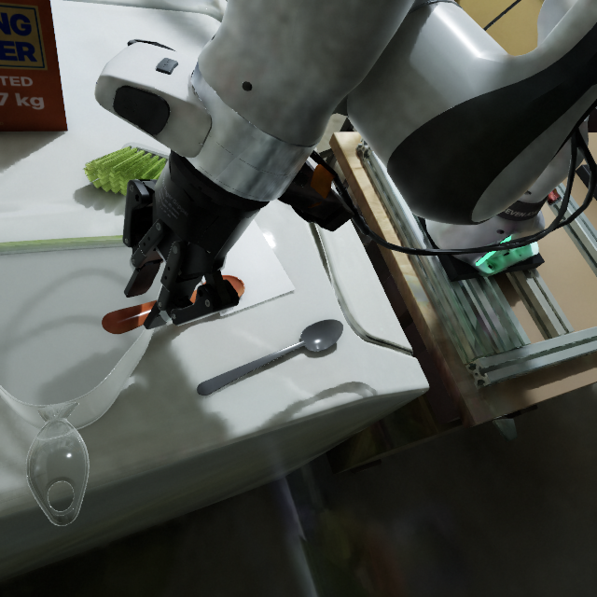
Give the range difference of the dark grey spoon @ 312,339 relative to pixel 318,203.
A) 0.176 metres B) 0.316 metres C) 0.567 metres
A
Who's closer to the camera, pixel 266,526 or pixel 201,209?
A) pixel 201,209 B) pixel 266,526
A
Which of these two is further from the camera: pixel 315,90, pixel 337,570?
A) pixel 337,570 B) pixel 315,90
A
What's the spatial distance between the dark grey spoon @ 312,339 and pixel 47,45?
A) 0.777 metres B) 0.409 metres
B
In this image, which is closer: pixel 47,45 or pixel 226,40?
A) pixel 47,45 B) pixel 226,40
B
